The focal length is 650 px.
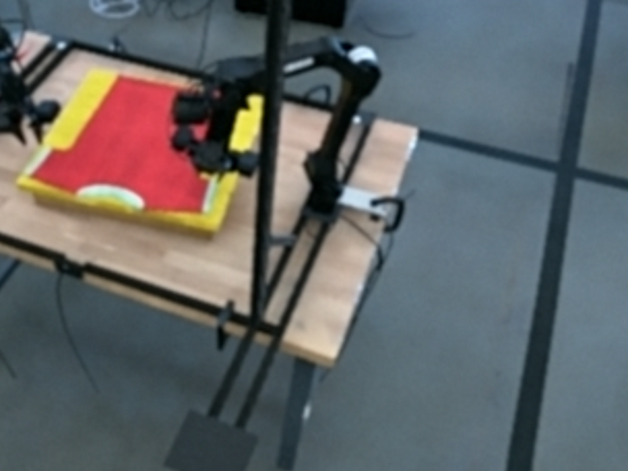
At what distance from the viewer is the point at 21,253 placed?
4.668 ft

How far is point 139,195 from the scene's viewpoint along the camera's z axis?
1447 mm

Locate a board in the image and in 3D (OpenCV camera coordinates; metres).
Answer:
[143,220], at (-0.395, -0.036, 1.482)

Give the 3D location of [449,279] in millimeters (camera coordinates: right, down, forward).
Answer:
(477, 171, 2482)

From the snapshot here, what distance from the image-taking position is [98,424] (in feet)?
6.307

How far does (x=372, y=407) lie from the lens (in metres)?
2.087

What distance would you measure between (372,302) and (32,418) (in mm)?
1229

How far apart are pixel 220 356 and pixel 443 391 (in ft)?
2.403

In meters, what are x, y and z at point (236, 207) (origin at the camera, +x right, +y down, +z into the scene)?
(-0.190, -0.064, 1.573)

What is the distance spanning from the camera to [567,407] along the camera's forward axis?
2.175 metres

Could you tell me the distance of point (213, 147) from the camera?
4.299 feet

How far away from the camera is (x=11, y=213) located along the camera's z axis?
1.485 metres

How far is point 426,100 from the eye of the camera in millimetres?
3192

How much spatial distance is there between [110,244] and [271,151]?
24.76 inches
